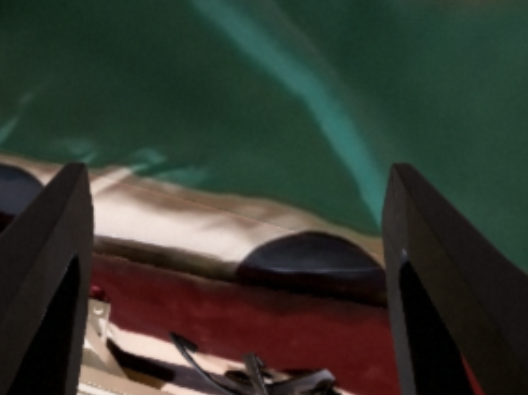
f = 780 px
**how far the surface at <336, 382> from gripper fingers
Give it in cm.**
About 43.0 cm.

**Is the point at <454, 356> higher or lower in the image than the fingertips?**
Lower.

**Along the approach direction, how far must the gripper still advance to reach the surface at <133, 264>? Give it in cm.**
About 23.5 cm.

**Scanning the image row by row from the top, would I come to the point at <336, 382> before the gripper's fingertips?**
No.

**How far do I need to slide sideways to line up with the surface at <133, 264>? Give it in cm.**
Left: 6.3 cm.

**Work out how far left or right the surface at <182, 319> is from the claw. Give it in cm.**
Left: 3.1 cm.

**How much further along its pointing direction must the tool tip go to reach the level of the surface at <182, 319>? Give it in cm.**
About 22.0 cm.

